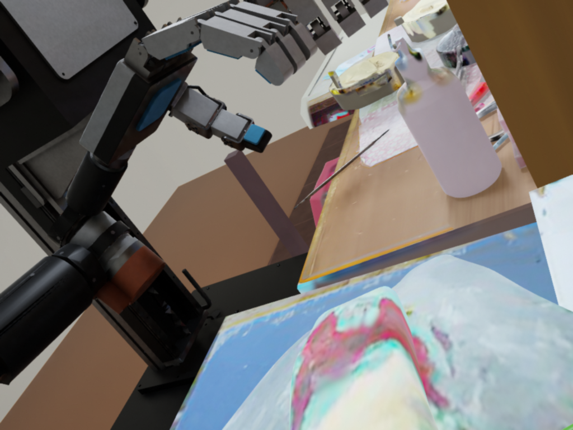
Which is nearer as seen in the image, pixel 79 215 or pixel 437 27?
pixel 79 215

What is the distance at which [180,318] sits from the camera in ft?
4.302

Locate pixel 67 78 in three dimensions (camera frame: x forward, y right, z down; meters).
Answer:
(0.859, -0.302, -0.188)

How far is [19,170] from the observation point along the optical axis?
3.396 ft

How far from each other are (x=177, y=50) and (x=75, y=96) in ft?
1.215

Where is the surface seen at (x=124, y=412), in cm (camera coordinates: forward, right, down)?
(128.1, -33.4, 40.8)

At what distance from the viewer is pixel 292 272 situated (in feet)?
4.468

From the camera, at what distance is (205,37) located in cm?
53.6

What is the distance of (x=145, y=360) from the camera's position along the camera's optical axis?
130.5cm

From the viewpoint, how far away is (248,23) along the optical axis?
553mm

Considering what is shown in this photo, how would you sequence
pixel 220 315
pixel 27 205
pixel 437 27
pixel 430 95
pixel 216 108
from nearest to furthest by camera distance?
1. pixel 430 95
2. pixel 216 108
3. pixel 437 27
4. pixel 27 205
5. pixel 220 315

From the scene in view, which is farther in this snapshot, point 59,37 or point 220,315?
point 220,315

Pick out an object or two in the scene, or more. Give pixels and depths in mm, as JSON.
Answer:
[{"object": "yellow plaster dental mold", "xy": [360, 84], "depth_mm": 756}, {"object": "plastic liquid bottle", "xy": [450, 146], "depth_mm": 450}]

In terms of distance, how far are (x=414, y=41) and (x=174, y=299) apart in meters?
0.731

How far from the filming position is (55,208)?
1.069m

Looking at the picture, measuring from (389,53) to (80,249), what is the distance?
45.3 centimetres

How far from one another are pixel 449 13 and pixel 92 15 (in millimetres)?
522

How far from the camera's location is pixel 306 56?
1.919 ft
